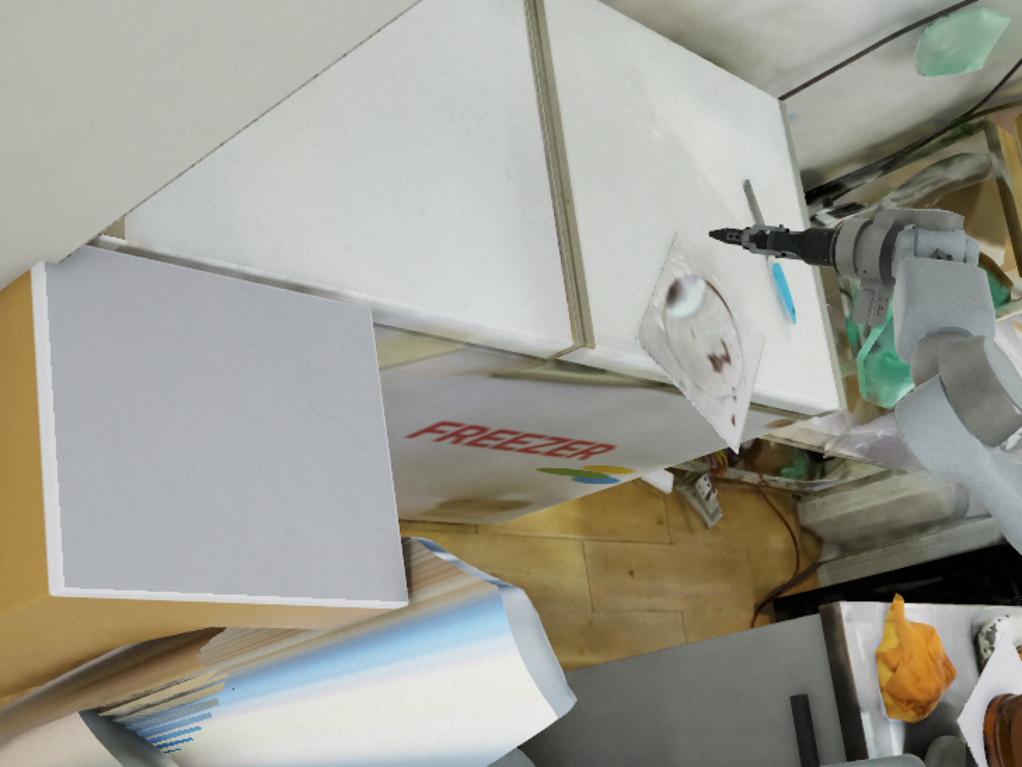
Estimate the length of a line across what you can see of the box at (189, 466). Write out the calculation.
Actual size ≈ 30.2 cm
Edge pixels: (181, 266), (197, 626)
Apparent size = √((197 − 181)² + (626 − 266)²) = 360 px
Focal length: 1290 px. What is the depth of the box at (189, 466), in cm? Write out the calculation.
Depth = focal length × actual size ÷ apparent size = 1290 × 30.2 ÷ 360 = 108.2 cm
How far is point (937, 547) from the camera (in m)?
3.142
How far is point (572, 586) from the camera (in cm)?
257.1
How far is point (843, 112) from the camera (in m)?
2.254
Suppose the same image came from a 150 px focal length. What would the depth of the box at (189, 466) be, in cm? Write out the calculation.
Depth = focal length × actual size ÷ apparent size = 150 × 30.2 ÷ 360 = 12.6 cm
